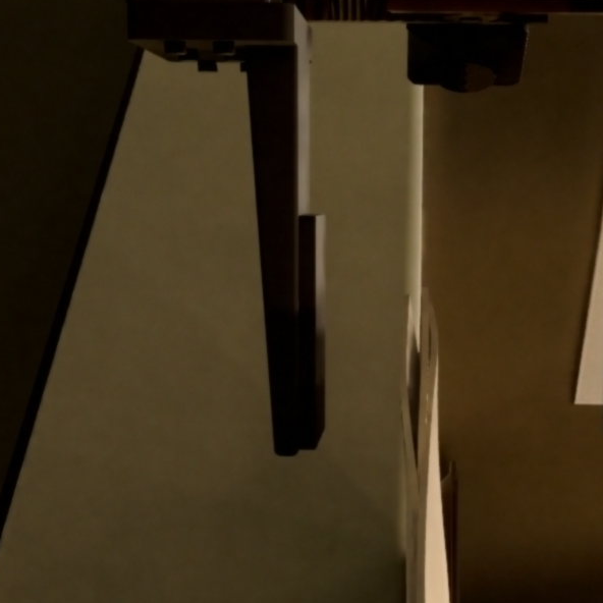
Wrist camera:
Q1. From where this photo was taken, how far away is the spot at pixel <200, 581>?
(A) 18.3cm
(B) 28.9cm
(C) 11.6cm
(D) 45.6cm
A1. B

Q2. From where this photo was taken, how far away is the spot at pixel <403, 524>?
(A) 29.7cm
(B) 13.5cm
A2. A

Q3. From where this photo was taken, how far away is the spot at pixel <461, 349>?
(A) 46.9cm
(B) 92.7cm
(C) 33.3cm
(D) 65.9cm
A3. D

